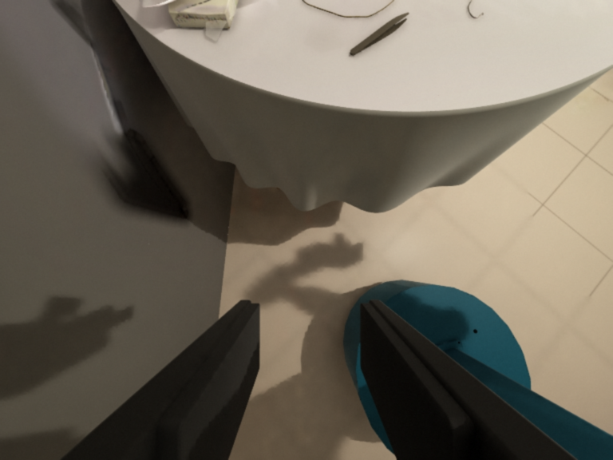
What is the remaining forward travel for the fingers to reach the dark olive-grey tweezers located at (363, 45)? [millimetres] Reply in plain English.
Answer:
The dark olive-grey tweezers located at (363, 45) is 161mm ahead.
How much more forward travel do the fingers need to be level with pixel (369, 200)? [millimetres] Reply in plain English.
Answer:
376mm along the approach axis.
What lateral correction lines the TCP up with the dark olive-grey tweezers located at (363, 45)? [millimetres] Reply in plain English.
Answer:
68mm right, approximately.
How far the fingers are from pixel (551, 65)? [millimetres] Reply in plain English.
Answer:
Roughly 408mm.
